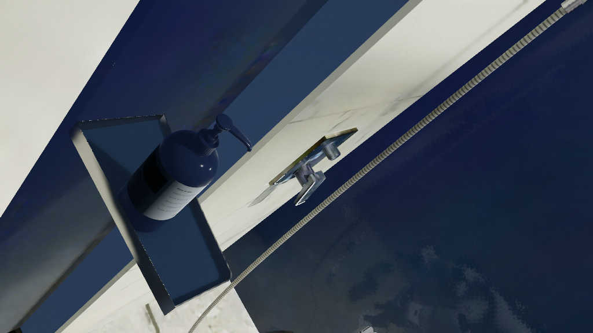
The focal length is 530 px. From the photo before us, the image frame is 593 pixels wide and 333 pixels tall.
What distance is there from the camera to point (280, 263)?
1.936 meters

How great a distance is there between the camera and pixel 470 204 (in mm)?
1463

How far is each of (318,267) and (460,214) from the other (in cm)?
56.4

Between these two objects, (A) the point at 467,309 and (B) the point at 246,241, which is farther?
(B) the point at 246,241

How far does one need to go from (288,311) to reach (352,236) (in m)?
0.445

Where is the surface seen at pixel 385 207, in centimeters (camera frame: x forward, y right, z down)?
(162.5, 27.6, 12.6)

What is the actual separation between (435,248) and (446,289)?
0.411ft

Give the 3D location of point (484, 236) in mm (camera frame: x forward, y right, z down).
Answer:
(1457, 520, 195)

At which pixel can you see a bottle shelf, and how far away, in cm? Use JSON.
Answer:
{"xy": [184, 277], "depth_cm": 66.1}

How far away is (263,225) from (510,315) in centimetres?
89.2

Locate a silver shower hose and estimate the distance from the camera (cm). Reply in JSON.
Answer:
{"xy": [421, 123], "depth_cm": 106.5}

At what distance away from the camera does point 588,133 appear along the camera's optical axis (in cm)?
125.8

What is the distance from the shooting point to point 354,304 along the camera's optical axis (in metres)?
1.771

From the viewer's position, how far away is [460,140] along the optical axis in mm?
1446

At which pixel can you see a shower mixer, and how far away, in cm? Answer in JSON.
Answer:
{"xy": [317, 155], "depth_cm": 108.3}

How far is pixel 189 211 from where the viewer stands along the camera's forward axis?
72.2cm

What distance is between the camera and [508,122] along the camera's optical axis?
136.1 cm

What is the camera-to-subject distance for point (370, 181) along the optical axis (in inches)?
64.61

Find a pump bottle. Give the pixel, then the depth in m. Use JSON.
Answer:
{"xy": [160, 196], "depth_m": 0.597}

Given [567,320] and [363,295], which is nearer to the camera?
[567,320]
